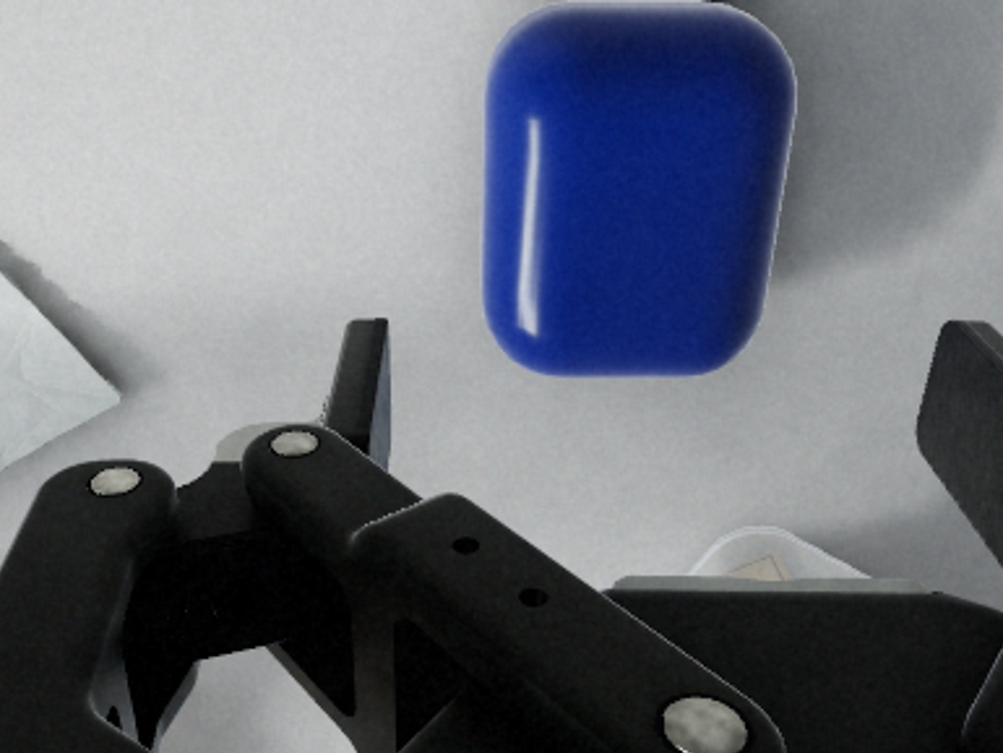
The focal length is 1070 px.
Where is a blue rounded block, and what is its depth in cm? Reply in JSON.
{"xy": [696, 115], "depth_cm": 22.3}
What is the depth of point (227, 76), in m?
0.27
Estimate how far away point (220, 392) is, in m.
0.31
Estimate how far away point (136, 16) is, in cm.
26.0
